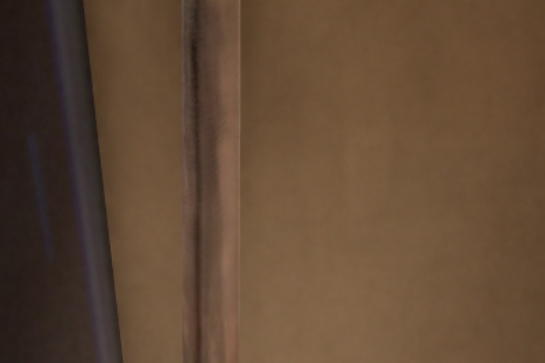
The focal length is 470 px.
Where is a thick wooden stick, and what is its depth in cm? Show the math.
Pixel: (209, 54)
Edge pixels: (182, 187), (239, 187)
Apparent size = 239 - 182 = 57 px
Real size ≈ 1.1 cm
Depth = focal length · real size / apparent size = 470 · 1.1 / 57 = 9.1 cm
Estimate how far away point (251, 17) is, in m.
0.115
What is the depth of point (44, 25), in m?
0.093
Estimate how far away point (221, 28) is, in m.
0.083
